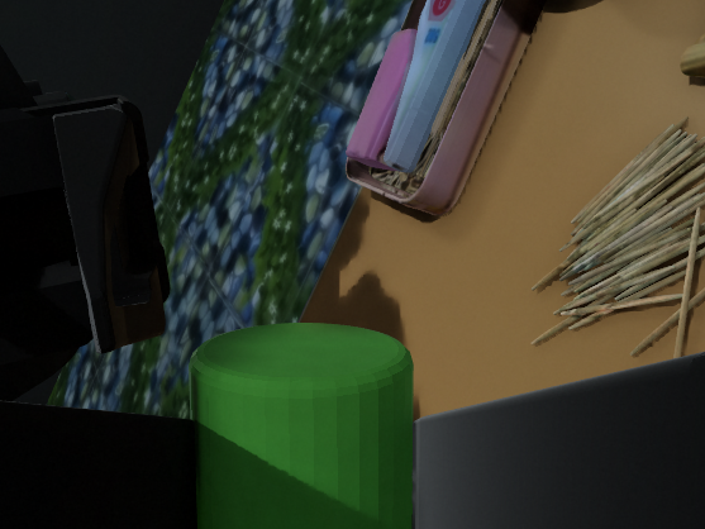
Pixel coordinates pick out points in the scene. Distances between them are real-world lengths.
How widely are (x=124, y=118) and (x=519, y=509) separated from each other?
25.6 cm

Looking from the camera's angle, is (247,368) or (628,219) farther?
(628,219)

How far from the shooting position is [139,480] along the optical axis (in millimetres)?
68

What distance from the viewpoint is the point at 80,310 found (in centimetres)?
30.3

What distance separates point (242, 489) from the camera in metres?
0.082

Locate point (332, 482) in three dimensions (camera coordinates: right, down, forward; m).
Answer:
(-0.002, 0.017, 0.082)

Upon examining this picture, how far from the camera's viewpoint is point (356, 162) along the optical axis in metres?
0.457

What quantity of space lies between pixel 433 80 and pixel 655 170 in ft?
0.422

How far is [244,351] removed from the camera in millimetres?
88

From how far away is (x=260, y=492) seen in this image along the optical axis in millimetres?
82

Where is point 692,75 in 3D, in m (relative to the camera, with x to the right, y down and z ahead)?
(0.099, -0.055, 0.302)

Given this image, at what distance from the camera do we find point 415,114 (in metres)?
0.412

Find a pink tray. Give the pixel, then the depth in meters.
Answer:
[458, 137], 0.392 meters

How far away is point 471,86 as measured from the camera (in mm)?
388

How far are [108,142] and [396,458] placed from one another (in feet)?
0.667

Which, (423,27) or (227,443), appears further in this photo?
(423,27)

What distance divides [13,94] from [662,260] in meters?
0.192

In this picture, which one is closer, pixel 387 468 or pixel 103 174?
pixel 387 468
